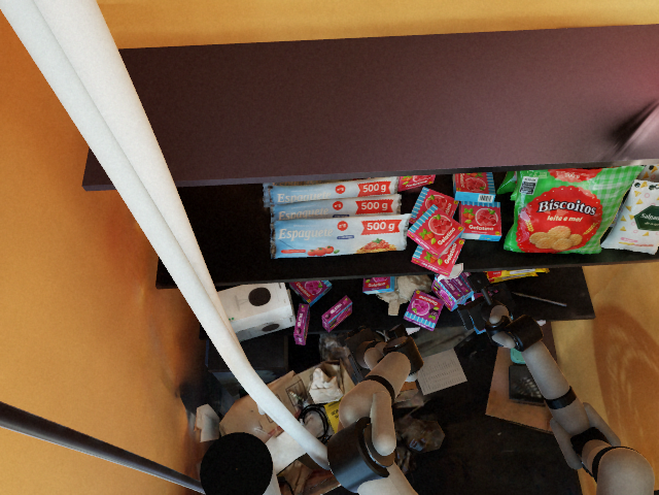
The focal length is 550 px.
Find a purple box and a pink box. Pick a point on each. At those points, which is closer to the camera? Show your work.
Purple box: at (341, 306), depth ≈ 148.2 cm
Pink box: at (428, 261), depth ≈ 118.6 cm
Depths: 118.6 < 148.2
Answer: pink box
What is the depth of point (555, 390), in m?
1.172
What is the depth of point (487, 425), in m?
1.784
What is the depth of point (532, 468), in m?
1.723
